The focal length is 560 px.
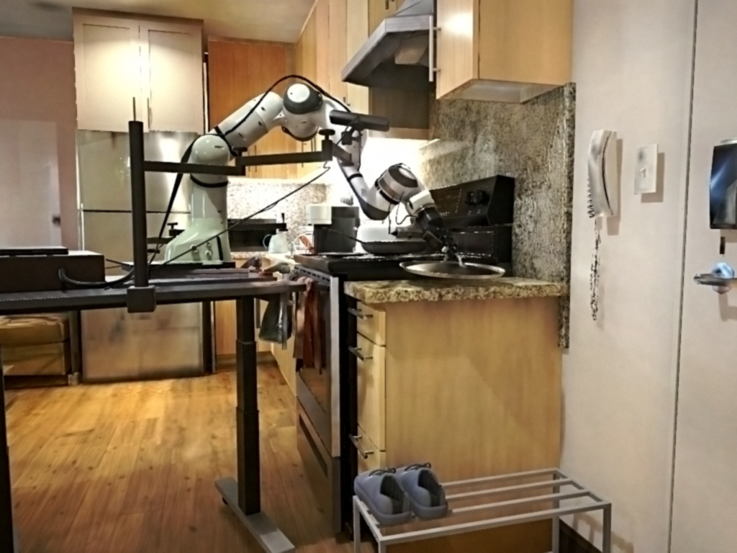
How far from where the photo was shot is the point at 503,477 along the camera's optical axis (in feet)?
5.19

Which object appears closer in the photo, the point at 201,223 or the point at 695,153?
the point at 695,153

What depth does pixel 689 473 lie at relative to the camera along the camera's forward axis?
1.28 metres

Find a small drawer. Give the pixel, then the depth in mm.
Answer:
(375, 327), 1595 mm

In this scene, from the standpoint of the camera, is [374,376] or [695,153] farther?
[374,376]

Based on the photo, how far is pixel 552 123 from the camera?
1.71m

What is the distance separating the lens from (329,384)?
1.82 metres

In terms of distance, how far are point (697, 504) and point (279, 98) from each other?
157.5 cm

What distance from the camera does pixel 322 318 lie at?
1.91 metres

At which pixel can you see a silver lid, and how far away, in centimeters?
(485, 269), 164.6 centimeters

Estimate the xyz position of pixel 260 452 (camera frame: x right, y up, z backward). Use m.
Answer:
(-0.506, -0.828, -2.641)

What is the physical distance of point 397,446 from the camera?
5.257 ft

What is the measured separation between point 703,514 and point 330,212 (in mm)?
2107

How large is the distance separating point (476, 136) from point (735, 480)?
56.80 inches

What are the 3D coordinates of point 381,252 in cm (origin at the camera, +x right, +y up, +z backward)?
(5.5, 10.0, -233.5)

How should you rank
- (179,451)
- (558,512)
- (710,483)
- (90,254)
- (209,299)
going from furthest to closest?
(179,451)
(209,299)
(90,254)
(558,512)
(710,483)

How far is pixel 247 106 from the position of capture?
1.75 meters

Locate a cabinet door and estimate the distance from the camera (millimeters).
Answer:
(463, 18), 1605 millimeters

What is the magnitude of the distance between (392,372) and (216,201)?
0.74 meters

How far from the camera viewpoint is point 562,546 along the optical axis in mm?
1750

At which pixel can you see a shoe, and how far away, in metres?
[391,507], 1.322 metres
